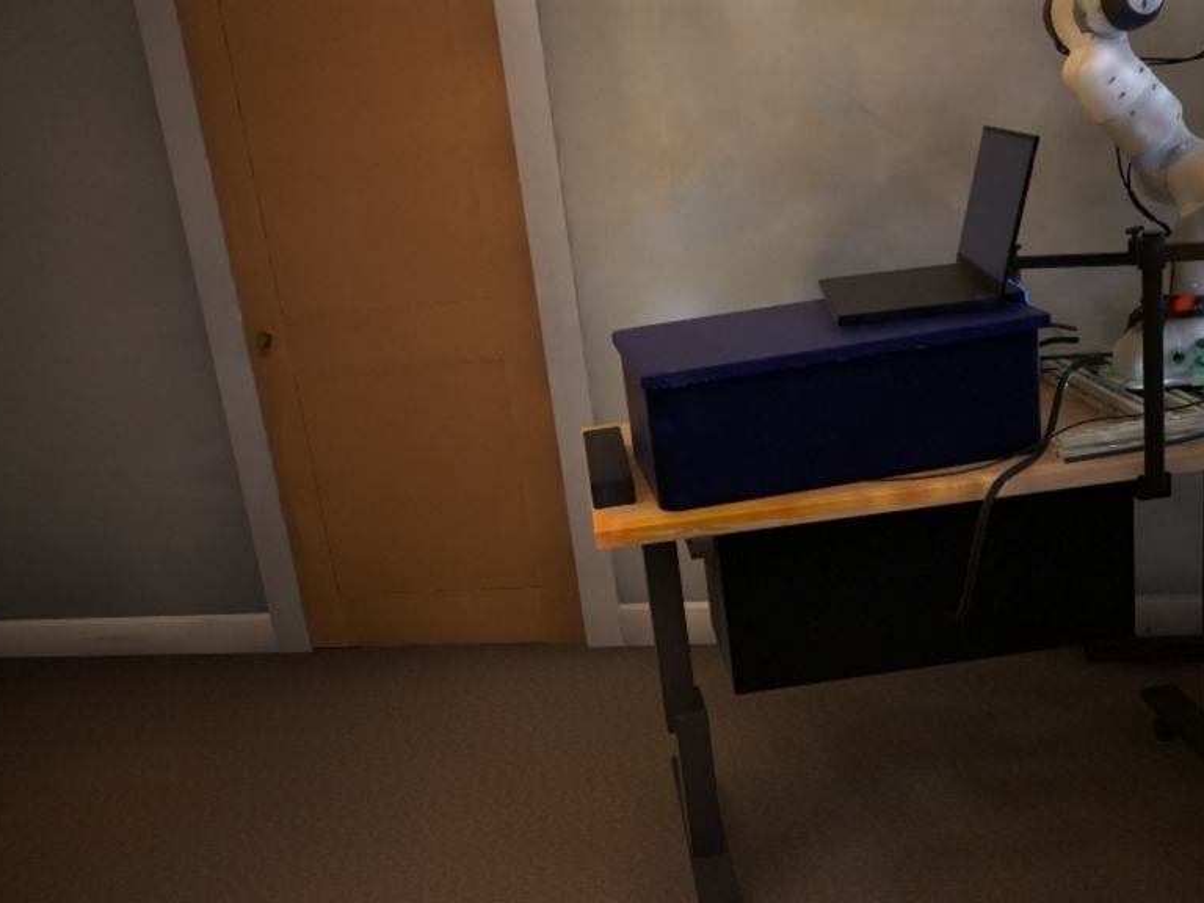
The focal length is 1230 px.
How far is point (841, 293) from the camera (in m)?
2.137
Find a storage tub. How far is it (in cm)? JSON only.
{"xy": [781, 414], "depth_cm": 188.2}
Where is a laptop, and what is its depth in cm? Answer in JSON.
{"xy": [936, 286], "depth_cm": 209.1}
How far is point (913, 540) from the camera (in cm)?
205.1
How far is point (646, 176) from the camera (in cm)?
302.9
